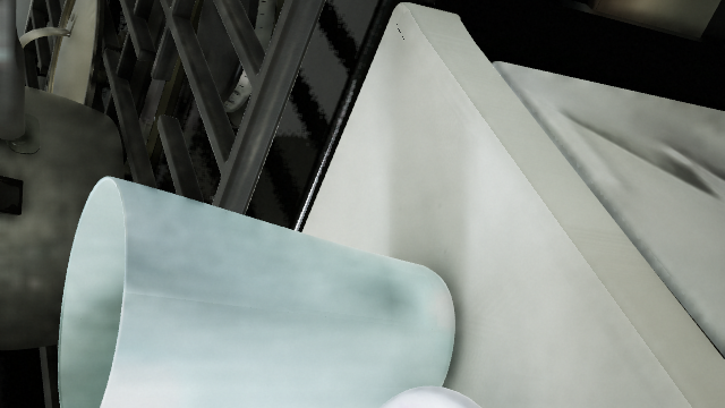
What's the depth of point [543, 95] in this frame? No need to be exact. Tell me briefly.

The distance from the camera to point [543, 95] is 0.46 m.

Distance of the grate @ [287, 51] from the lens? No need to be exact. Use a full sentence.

Seen from the camera, the grate @ [287, 51] lies at a depth of 0.52 m.

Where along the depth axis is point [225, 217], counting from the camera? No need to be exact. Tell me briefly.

The camera's distance to point [225, 217] comes out to 0.38 m.

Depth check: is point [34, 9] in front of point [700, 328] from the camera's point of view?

No

